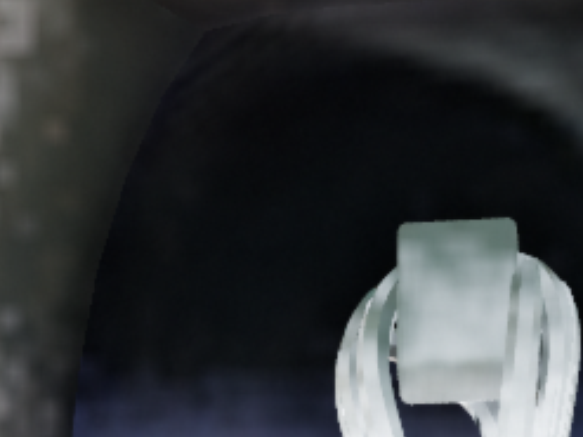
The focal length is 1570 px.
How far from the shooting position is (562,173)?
0.556ft

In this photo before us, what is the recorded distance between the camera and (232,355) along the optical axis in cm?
16.9

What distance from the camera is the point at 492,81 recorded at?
0.597 feet

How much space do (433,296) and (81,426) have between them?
0.167ft

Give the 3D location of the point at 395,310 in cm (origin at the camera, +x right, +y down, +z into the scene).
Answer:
(1.0, 0.9, 15.1)

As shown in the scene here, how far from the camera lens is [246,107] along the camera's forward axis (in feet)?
0.636

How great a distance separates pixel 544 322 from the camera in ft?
0.480

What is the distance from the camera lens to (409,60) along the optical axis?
0.190m

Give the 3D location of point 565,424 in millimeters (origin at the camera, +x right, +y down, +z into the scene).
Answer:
(24, 18, 138)

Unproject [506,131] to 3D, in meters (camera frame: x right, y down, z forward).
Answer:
(0.024, -0.010, 0.176)

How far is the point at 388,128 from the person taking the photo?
18.2 cm

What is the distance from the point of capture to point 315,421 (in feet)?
0.534

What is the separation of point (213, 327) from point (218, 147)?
0.027 metres

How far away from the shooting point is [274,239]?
0.176 meters

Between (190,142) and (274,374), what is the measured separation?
4.0 cm
